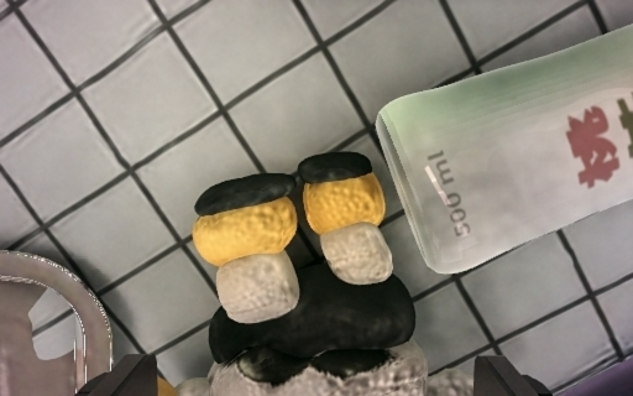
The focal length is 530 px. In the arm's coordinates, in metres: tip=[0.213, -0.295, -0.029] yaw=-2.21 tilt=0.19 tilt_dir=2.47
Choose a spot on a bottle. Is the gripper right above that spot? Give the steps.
Bottle: at (456, 140)
Spot straight below the gripper: (317, 325)
Error right in the picture ≈ 0.041 m
Error up in the picture ≈ 0.063 m
Picture right, in the arm's axes = (cos(yaw), sin(yaw)) = (cos(-2.21), sin(-2.21)) = (-0.597, -0.803)
Picture up, in the arm's axes = (-sin(yaw), cos(yaw)) = (0.803, -0.597)
Move = error right · picture right + error up · picture up = 0.041 · (-0.597, -0.803) + 0.063 · (0.803, -0.597) = (0.026, -0.071) m
Target = tip + move = (0.213, -0.295) + (0.026, -0.071) = (0.239, -0.366) m
Length of the move = √(0.026² + (-0.071)²) = 0.076 m
Lined up (within 0.02 m)? 0.076 ≥ 0.02, so no
